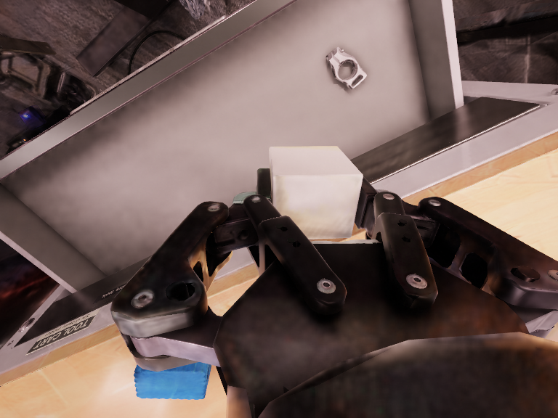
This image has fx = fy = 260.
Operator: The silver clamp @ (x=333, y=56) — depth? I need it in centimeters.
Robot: The silver clamp @ (x=333, y=56) has a depth from the camera of 31.4 centimeters.
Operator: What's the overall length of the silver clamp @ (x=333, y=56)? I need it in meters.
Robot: The object referred to as the silver clamp @ (x=333, y=56) is roughly 0.053 meters long.
